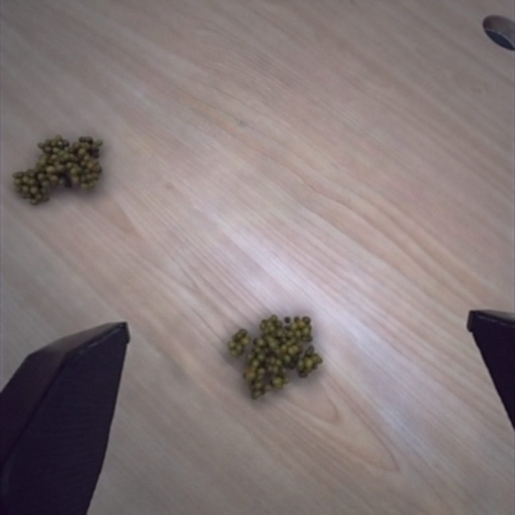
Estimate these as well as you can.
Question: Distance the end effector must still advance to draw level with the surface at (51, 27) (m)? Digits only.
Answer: 0.254

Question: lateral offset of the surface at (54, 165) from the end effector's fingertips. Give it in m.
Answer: 0.125 left

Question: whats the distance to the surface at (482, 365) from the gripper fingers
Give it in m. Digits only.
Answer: 0.203

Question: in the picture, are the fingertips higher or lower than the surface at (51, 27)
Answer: lower

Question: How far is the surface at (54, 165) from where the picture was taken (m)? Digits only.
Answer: 0.243

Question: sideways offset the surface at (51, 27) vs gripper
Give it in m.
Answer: 0.154 left

